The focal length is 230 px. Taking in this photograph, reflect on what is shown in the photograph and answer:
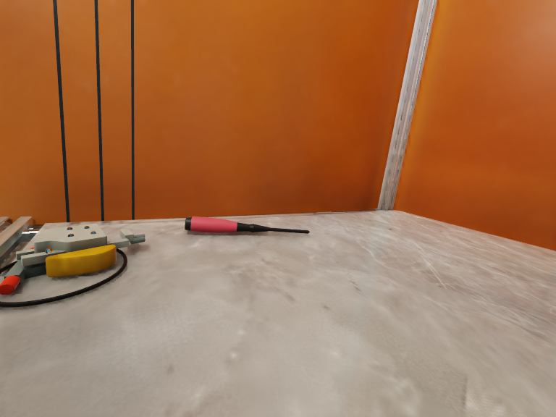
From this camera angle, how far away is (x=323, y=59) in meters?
0.47

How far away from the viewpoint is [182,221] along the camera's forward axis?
1.047 feet

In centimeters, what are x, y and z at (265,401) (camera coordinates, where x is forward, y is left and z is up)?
(9.8, 0.5, -8.1)

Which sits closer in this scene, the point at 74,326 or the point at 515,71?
the point at 74,326

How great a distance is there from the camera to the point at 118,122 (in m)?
0.32

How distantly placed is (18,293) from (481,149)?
29.06 inches

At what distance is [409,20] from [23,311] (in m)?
0.84

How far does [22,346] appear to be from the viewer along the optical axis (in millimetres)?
109

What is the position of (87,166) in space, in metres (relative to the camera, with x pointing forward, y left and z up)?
(0.307, 0.250, 0.056)

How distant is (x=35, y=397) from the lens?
0.09 m

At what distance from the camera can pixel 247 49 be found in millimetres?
386

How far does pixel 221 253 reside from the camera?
0.23 metres

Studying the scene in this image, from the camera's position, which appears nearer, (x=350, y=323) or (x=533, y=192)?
(x=350, y=323)

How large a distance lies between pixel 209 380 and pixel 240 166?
1.177 feet

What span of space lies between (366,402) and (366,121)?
1.959ft

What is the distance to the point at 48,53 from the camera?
0.27 meters

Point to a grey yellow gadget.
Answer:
[93,250]

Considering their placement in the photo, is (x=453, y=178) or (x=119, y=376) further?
(x=453, y=178)
